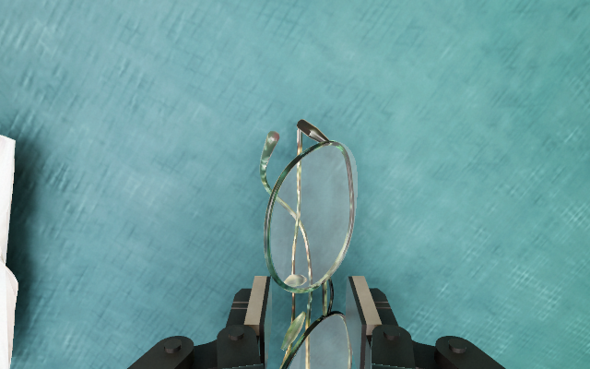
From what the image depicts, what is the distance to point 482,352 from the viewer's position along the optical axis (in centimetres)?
12.0

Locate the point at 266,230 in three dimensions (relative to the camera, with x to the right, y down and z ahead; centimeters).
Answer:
(-0.9, 1.4, 13.0)

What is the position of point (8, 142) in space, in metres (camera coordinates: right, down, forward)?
(-0.106, -0.016, 0.153)

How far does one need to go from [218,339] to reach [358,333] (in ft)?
0.159

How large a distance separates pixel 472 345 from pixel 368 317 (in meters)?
0.033

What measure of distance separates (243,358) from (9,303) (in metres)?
0.127

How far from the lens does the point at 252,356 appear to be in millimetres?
118

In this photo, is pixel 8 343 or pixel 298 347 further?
pixel 8 343

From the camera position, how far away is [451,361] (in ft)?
0.382

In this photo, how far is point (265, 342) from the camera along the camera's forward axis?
139 millimetres

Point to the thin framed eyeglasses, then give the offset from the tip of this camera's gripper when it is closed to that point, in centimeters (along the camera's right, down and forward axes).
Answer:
(310,199), offset (-0.1, -4.3, -2.5)

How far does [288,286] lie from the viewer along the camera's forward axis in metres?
0.144

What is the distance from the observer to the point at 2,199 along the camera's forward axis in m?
0.161

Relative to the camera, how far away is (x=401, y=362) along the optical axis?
4.57 inches

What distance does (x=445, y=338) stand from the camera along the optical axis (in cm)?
12.7

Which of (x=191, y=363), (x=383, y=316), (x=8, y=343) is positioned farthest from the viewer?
(x=8, y=343)

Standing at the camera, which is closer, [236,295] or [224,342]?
[224,342]
